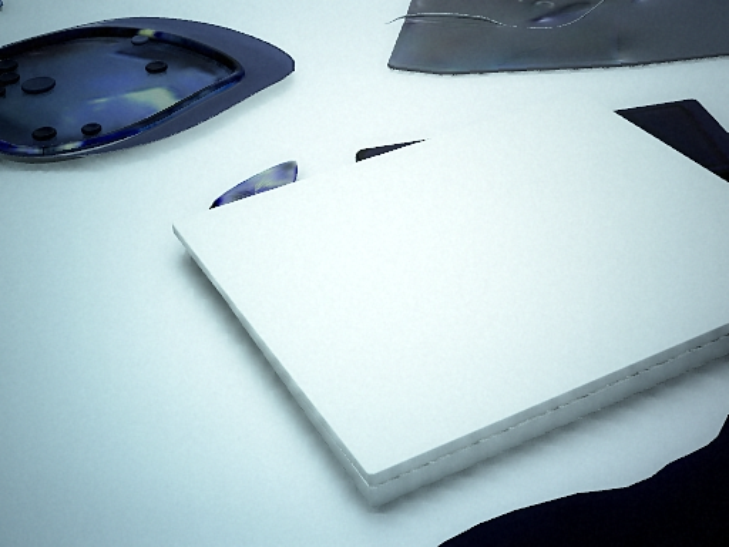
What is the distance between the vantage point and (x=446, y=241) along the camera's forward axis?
505 millimetres

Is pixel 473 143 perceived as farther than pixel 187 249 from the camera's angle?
Yes

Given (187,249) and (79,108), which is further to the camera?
(79,108)

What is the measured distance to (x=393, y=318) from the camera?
18.31 inches

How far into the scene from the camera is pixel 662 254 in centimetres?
48.7

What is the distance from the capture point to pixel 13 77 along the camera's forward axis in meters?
0.690

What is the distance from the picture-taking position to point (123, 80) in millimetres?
682

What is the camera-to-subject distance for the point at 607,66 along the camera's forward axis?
0.658 meters

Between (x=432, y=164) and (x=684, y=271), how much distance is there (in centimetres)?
12.8

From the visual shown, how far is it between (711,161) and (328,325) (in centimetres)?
19.6

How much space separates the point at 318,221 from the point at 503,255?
3.12 inches

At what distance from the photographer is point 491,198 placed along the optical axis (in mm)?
530

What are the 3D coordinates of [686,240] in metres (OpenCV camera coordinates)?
(0.123, -0.013, 0.494)

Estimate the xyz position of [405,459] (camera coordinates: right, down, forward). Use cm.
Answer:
(1.3, 5.8, 40.2)

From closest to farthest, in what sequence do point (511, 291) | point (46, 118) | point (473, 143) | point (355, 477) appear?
1. point (355, 477)
2. point (511, 291)
3. point (473, 143)
4. point (46, 118)

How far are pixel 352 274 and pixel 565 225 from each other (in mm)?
88

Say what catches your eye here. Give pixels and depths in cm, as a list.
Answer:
- white square slab (412, 259): 49.6 cm
- dark blue tray (124, 100): 66.2 cm

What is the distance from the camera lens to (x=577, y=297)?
1.535 feet
